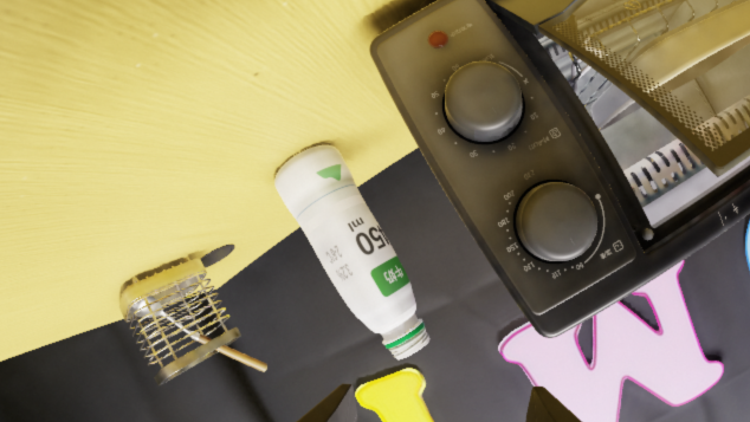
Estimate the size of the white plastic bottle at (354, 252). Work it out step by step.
Real size ≈ 19.3 cm
Edges: (298, 153), (412, 353)
Size in the image = sqrt((412 - 298)^2 + (353 - 153)^2) = 230 px
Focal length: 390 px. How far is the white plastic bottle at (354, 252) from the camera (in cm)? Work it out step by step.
Distance from the camera = focal length * real size / size in the image = 390 * 19.3 / 230 = 32.7 cm
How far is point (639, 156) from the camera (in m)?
0.377
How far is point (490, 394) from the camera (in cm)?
69.2
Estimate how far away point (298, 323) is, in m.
0.813
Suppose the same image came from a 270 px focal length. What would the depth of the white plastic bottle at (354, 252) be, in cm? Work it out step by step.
Distance from the camera = focal length * real size / size in the image = 270 * 19.3 / 230 = 22.7 cm
